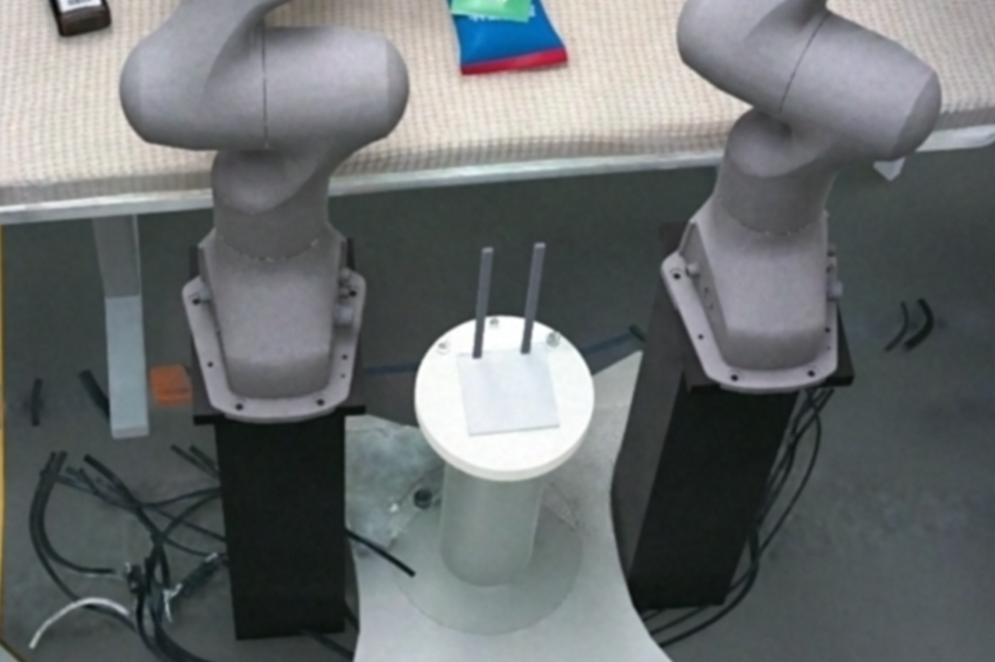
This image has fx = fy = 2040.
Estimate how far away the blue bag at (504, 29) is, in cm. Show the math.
Real span ≈ 10.8 cm
Opposite edges: (457, 38), (550, 22)
Span in pixels = √((550 − 457)² + (38 − 22)²) = 94 px
Distance from the camera = focal length × real span ÷ span in pixels = 2040 × 10.8 ÷ 94 = 234.4 cm
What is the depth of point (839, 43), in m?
1.837
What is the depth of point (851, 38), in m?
1.842
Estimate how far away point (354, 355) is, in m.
2.056
